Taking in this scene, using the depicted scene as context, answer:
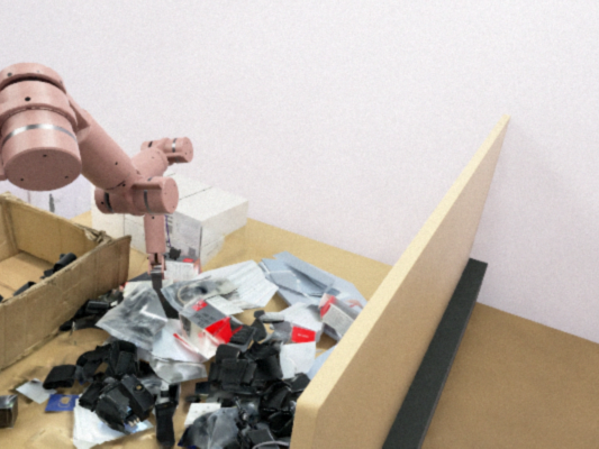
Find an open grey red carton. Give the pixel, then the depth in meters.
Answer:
[210, 335], 1.029 meters

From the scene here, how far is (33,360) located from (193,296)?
338mm

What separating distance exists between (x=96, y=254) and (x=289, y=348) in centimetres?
45.6

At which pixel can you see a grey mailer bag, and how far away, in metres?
(290, 276), 1.409 metres

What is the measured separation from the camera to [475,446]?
105.5 cm

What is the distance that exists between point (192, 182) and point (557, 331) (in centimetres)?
106.6

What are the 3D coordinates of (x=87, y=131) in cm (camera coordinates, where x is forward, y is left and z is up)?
(78.9, 29.9, 13.1)

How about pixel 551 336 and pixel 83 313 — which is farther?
pixel 551 336

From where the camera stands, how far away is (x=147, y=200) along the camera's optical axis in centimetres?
95.3

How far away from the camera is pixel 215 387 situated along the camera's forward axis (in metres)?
1.058

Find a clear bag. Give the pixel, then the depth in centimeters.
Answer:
(184, 289), 114.9 centimeters

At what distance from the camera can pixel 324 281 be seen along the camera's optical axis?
4.562ft

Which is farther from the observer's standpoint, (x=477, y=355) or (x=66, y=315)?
(x=477, y=355)

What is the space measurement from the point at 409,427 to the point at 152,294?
553 millimetres

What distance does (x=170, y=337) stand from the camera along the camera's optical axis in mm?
1101

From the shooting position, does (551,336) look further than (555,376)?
Yes

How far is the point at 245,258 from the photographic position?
155.9 centimetres

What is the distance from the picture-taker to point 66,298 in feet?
3.777

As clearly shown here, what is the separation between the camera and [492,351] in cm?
132.5

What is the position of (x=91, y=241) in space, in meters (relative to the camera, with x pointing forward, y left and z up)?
(1.280, 0.476, -0.040)

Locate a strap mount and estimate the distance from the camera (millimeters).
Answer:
(256, 331), 1095 millimeters
